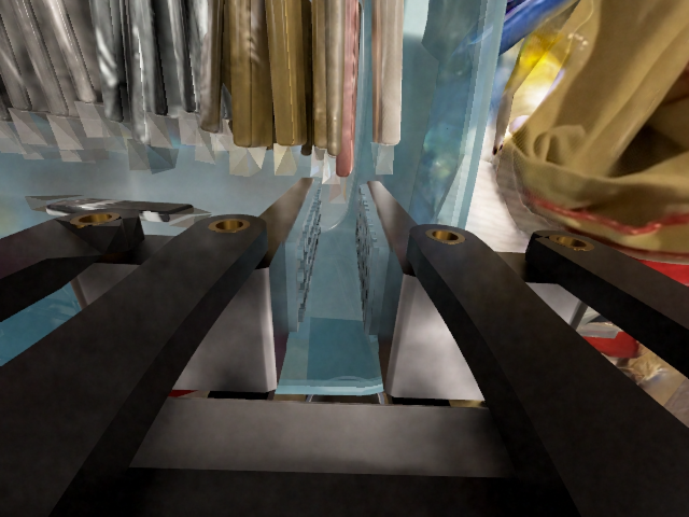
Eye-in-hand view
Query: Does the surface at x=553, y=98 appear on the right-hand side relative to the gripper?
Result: Yes.
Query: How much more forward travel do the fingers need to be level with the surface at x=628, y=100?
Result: About 47mm.
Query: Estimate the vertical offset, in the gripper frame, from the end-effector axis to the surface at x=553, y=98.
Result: Up by 42mm.
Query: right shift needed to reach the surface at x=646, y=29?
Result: Yes.
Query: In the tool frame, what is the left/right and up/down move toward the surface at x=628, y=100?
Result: Right by 135mm and up by 40mm.
